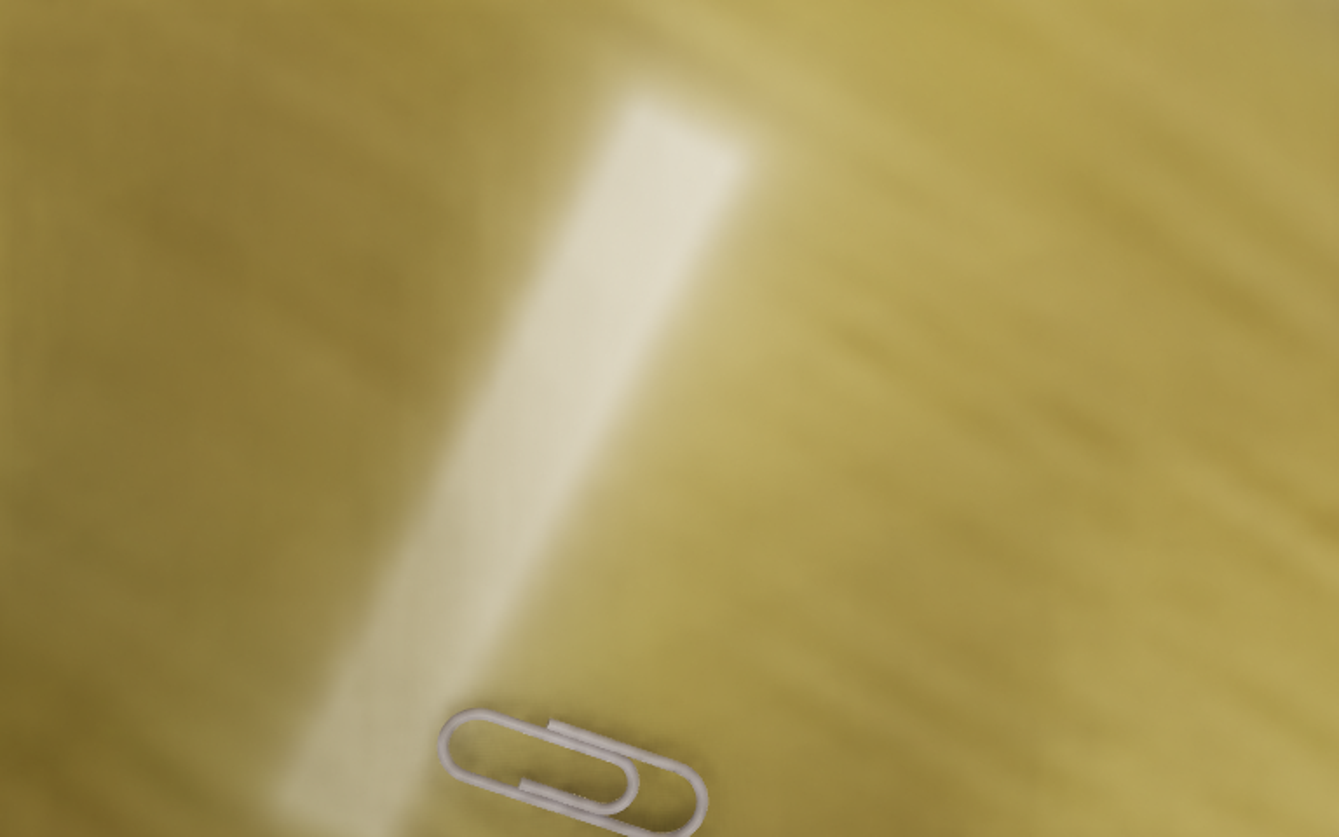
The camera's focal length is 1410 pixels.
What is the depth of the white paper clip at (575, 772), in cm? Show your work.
True size ~ 2.8 cm
Opposite edges: (441, 728), (705, 816)
Apparent size = sqrt((705 - 441)**2 + (816 - 728)**2) = 278 px
Distance = focal length * true size / apparent size = 1410 * 2.8 / 278 = 14.2 cm
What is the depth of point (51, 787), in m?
0.137
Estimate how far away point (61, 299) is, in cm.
13.1
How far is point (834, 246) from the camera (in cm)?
14.1
